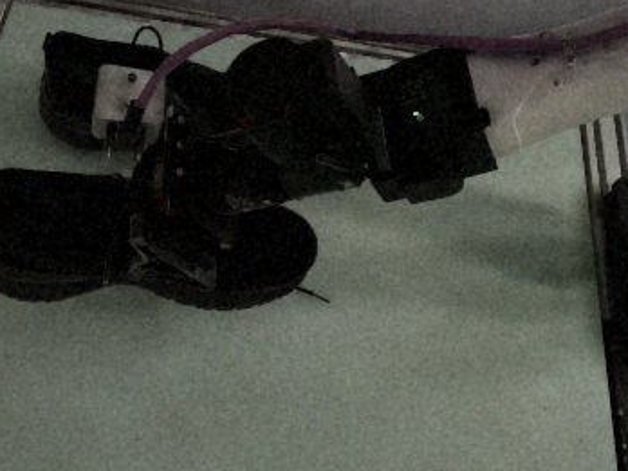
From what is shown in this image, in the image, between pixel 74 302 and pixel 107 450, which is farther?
pixel 74 302

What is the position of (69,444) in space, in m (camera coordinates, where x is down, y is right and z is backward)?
(0.186, -0.218, -0.608)

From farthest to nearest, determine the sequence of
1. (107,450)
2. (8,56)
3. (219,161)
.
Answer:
(8,56), (107,450), (219,161)

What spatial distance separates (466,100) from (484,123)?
0.81 inches

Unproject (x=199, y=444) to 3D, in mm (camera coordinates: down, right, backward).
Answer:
(192, -105, -627)

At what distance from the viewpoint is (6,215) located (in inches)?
19.11

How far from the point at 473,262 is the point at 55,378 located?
445 mm

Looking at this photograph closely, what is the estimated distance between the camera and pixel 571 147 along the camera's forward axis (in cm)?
84.5

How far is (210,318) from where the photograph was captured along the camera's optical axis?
2.221 ft

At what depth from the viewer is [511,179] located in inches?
31.86

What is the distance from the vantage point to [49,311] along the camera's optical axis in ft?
2.139

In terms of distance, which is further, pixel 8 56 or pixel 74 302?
pixel 8 56

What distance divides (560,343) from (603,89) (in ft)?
1.327

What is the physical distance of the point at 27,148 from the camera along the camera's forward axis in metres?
0.717

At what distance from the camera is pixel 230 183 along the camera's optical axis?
46.2cm

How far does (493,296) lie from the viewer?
742 millimetres

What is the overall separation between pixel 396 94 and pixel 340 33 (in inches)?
2.34

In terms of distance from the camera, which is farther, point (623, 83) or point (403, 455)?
point (403, 455)

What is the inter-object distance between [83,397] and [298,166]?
1.089 feet

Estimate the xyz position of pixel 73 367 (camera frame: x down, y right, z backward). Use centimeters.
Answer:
(12.3, -22.5, -63.5)

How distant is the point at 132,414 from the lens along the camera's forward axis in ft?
2.059

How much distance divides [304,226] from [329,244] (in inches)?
5.56

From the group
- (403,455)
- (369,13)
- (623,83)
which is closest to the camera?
(623,83)
